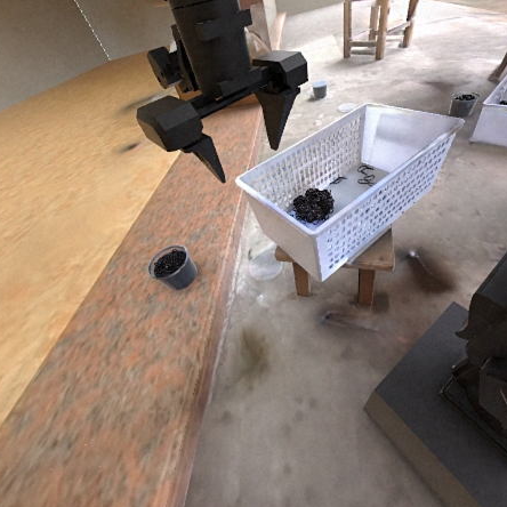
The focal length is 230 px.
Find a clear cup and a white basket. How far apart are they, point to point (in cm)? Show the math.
Clear cup: at (186, 270), depth ~ 43.9 cm
White basket: at (410, 150), depth ~ 38.7 cm
Gap across the image ~ 44.4 cm
Depth gap = 43.9 - 38.7 = 5.2 cm
Total distance = sqrt(gap across the image**2 + depth gap**2) = sqrt(44.4**2 + 5.2**2) = 44.7 cm
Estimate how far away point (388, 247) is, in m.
0.331
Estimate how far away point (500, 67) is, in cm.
94.4
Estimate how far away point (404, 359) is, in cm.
24.3
